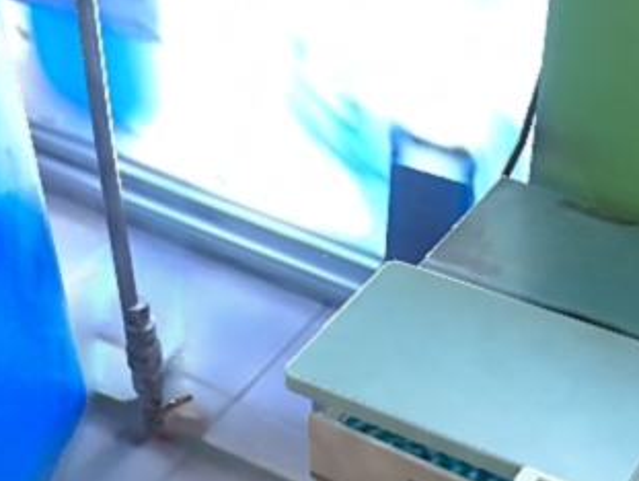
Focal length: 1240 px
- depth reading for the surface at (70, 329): 94.5 centimeters
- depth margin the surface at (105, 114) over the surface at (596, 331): 17.6 centimeters
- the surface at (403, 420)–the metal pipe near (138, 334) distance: 36.8 centimeters
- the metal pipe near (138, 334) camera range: 91.9 centimeters
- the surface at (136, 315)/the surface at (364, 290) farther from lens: the surface at (136, 315)
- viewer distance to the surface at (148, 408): 96.9 centimeters
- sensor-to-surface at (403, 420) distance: 59.2 centimeters
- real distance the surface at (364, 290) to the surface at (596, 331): 12.6 centimeters
